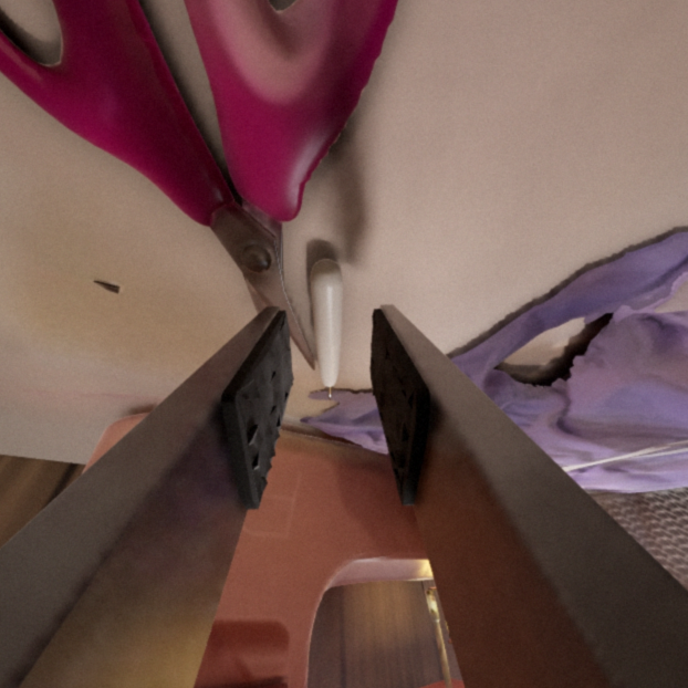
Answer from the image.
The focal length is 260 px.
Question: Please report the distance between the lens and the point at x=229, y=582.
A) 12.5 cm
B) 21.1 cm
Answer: A) 12.5 cm

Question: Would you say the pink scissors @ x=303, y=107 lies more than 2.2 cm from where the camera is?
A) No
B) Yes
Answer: B) Yes

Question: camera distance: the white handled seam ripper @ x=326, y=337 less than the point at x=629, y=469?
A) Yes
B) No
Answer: A) Yes

